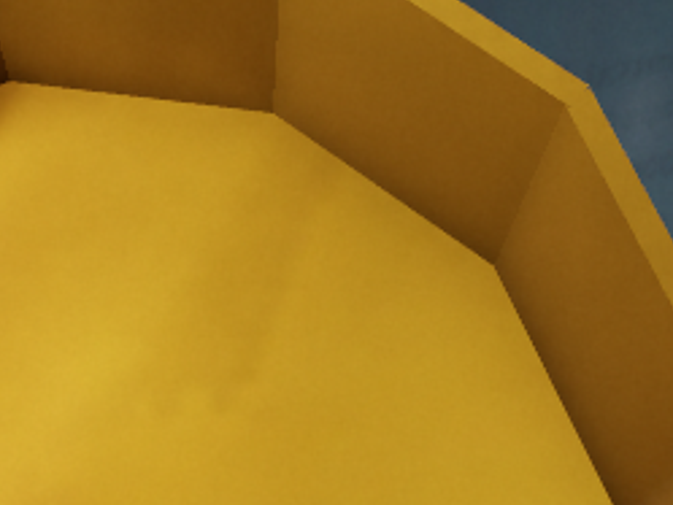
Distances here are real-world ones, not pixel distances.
<question>need distance the spot at pixel (x=160, y=419) to the spot at pixel (x=39, y=438)
Reply in plain English.</question>
<answer>My estimate is 0.7 cm.</answer>
<question>How far away does the spot at pixel (x=204, y=209) sit from the point where this was shot? Reply in plain English.</question>
<answer>9.2 cm from the camera.</answer>
<question>Along the viewing direction, how far away is the spot at pixel (x=579, y=468)? Reply in plain English.</question>
<answer>8.7 cm or so.</answer>
<question>Give the depth of the spot at pixel (x=136, y=341) relative to the camera. Reply in plain English.</question>
<answer>Looks like 8.8 cm.</answer>
<question>Could you estimate how far the spot at pixel (x=452, y=130) is from the camera? Reply in plain English.</question>
<answer>About 8.1 cm.</answer>
<question>I'd like to know the distance between the spot at pixel (x=282, y=352) and the spot at pixel (x=452, y=130). Reply in plain English.</question>
<answer>Somewhere around 1.7 cm.</answer>
<question>Let me know the depth of the spot at pixel (x=160, y=419). Reply in plain English.</question>
<answer>Estimated at 8.7 cm.</answer>
